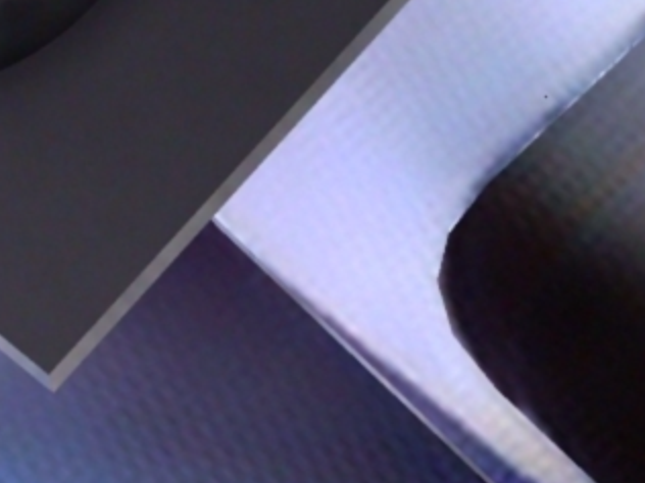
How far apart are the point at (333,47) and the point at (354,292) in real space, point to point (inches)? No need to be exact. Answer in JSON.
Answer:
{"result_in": 6}
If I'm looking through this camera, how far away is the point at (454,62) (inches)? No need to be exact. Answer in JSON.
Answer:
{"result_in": 27}
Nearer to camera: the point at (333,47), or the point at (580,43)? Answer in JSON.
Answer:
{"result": "point at (333,47)"}
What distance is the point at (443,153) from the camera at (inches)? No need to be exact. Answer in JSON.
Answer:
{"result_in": 27}
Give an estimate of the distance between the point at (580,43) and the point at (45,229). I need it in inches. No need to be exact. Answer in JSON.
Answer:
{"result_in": 8}
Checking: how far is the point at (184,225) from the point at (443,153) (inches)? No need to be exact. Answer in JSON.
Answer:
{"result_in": 7}
